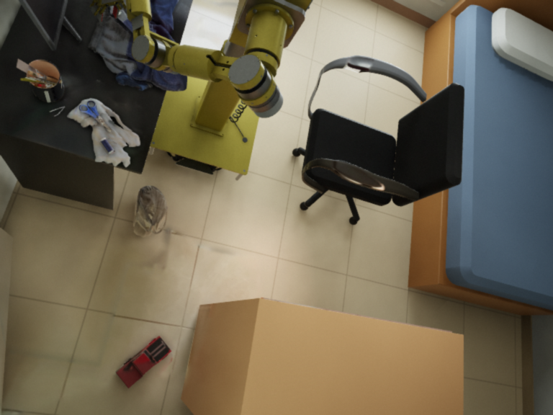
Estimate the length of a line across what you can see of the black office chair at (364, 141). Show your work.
Actual span: about 76.6 cm
Edges: (309, 126), (462, 169)
Span in the image = sqrt((462 - 309)^2 + (169 - 126)^2) = 159 px
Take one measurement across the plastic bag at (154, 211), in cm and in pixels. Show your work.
Actual span: about 14.6 cm
Edges: (134, 209), (167, 213)
Span in the image = sqrt((167 - 134)^2 + (213 - 209)^2) = 33 px
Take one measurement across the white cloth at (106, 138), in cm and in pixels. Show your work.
Actual span: about 24.7 cm
Edges: (75, 108), (129, 160)
Span in the image = sqrt((129 - 75)^2 + (160 - 108)^2) = 75 px
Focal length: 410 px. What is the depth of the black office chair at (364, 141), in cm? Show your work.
Depth = focal length * actual span / span in the image = 410 * 76.6 / 159 = 197.5 cm
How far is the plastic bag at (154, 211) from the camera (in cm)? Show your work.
Depth = focal length * actual span / span in the image = 410 * 14.6 / 33 = 181.4 cm
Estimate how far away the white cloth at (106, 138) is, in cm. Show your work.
Depth = focal length * actual span / span in the image = 410 * 24.7 / 75 = 135.0 cm
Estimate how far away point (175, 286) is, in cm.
214.0
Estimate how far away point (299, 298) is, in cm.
236.9
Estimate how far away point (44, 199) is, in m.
2.017
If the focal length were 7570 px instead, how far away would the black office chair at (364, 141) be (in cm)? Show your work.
Depth = focal length * actual span / span in the image = 7570 * 76.6 / 159 = 3646.9 cm
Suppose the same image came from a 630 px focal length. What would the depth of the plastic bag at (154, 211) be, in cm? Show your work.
Depth = focal length * actual span / span in the image = 630 * 14.6 / 33 = 278.7 cm
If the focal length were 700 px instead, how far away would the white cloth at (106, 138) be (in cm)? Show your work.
Depth = focal length * actual span / span in the image = 700 * 24.7 / 75 = 230.5 cm
